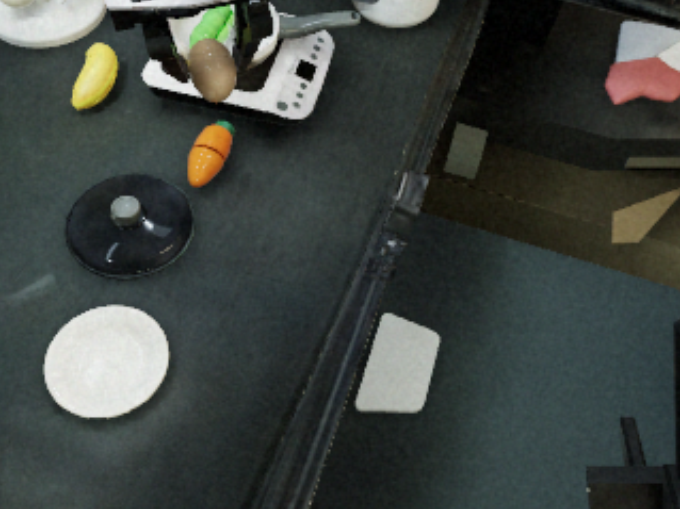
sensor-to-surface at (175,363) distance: 558 millimetres.
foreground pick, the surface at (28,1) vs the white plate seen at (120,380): The white plate seen at (120,380).
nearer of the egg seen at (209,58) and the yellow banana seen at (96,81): The egg.
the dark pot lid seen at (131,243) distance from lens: 600 millimetres.
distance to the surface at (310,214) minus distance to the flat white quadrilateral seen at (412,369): -152 millimetres.
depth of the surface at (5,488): 492 millimetres.
